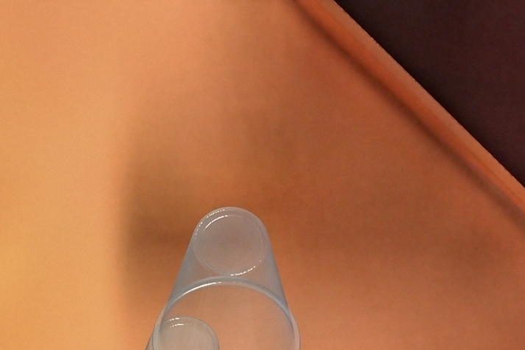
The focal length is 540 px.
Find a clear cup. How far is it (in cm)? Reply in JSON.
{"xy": [218, 346], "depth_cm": 14.0}
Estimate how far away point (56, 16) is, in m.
0.142
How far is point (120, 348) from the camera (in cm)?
18.3
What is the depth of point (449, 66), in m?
0.149
